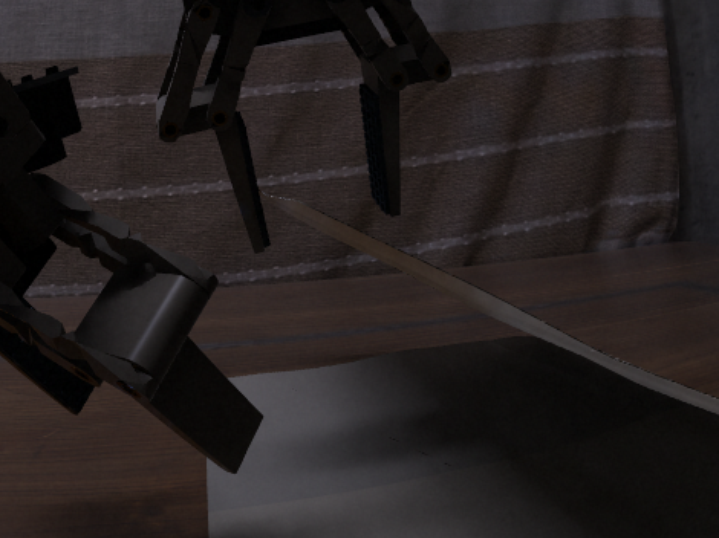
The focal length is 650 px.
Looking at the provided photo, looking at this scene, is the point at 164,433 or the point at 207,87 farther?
the point at 164,433

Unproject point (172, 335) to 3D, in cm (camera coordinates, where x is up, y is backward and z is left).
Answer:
(-1.4, -13.1, 3.9)

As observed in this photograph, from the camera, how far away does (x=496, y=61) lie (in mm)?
813

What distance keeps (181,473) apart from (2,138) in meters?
0.20

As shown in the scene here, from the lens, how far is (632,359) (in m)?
0.39

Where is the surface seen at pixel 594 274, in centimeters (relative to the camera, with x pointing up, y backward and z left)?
(-1.0, -69.3, -26.1)

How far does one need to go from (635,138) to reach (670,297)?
39.7 cm

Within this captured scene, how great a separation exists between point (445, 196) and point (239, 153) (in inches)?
23.51

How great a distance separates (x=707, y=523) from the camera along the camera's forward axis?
7.53 inches

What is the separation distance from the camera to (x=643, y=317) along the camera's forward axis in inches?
19.19

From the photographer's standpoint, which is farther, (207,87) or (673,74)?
(673,74)

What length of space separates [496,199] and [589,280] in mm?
206

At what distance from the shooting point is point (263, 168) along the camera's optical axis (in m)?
0.76

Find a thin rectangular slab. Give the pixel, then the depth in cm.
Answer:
(632,508), 21.3 cm

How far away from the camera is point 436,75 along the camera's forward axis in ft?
0.79

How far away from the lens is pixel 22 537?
215 mm

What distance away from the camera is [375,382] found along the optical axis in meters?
0.38
